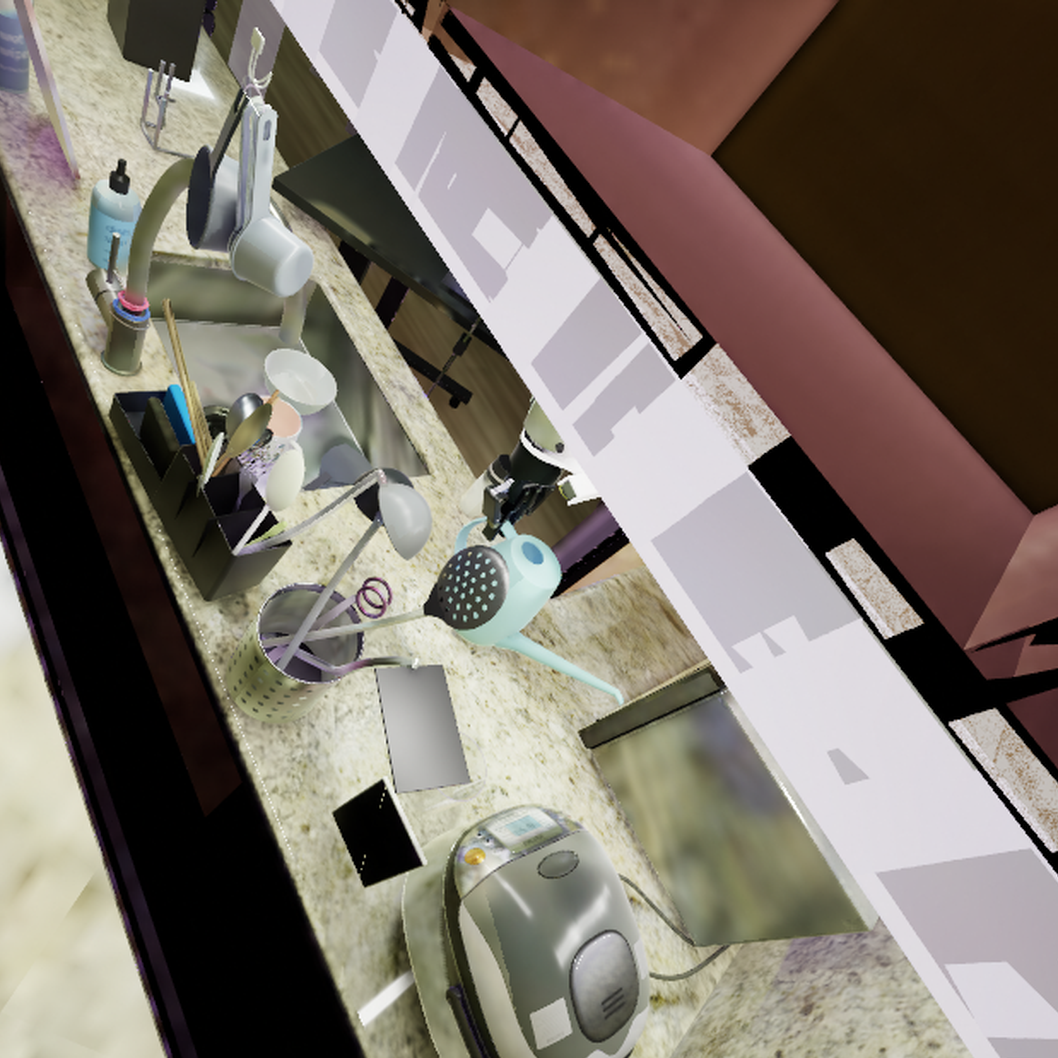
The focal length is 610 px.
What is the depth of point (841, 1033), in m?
0.655
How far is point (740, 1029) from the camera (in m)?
0.746
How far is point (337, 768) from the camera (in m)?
0.739
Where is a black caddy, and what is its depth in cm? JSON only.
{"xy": [211, 547], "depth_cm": 72.0}
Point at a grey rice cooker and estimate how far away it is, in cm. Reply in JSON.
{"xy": [513, 1019], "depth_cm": 52.7}
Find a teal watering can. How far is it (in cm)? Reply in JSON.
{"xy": [527, 585], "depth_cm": 83.9}
